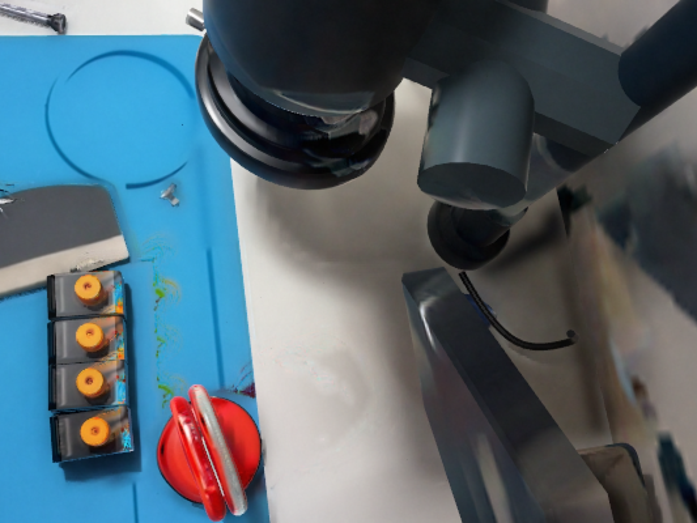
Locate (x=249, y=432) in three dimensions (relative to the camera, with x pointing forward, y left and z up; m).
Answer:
(0.373, 0.053, -0.091)

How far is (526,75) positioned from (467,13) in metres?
0.031

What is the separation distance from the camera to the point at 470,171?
24.8 cm

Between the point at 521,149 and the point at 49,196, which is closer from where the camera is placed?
the point at 521,149

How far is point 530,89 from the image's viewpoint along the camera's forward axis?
0.258 metres

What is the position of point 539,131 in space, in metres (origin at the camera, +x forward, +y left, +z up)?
(0.276, -0.075, 0.051)

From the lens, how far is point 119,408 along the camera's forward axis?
0.351m

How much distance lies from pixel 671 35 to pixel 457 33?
70mm

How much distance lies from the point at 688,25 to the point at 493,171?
0.074 metres

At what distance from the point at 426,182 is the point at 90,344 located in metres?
0.190

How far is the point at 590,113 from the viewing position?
0.260 metres

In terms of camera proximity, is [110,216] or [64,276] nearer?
[64,276]

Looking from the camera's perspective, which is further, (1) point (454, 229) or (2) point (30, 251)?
(1) point (454, 229)

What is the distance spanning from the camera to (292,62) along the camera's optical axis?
242 mm

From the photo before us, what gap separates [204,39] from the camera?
0.327 metres

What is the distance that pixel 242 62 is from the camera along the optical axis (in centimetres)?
25.8

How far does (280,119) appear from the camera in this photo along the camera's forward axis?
1.003 ft
